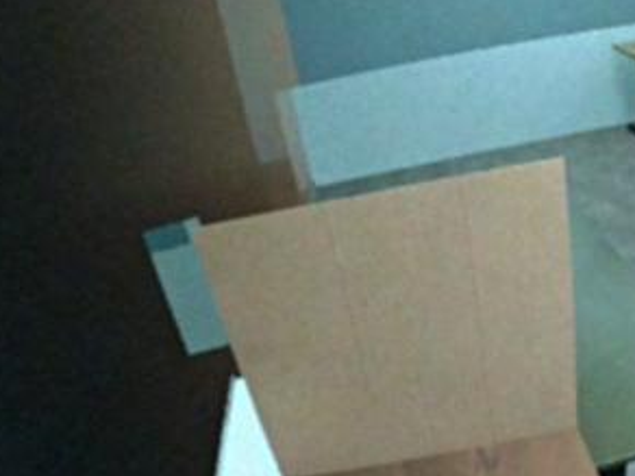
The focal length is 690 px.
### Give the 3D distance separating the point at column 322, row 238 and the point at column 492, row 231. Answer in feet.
1.2

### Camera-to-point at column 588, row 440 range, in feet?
5.5

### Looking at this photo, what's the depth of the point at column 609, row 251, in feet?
8.1

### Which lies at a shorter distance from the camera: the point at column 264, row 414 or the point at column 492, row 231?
point at column 492, row 231

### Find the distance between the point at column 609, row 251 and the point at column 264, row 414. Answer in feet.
4.9

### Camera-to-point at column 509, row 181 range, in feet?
4.6

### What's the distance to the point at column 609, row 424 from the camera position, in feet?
5.6

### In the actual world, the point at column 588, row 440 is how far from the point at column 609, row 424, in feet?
0.3

